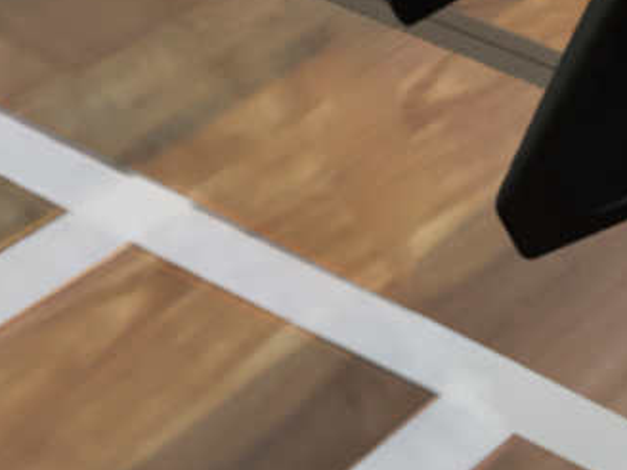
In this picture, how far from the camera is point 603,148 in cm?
~35.0 centimetres
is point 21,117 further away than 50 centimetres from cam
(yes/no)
yes
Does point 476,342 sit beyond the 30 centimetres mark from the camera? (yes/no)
yes
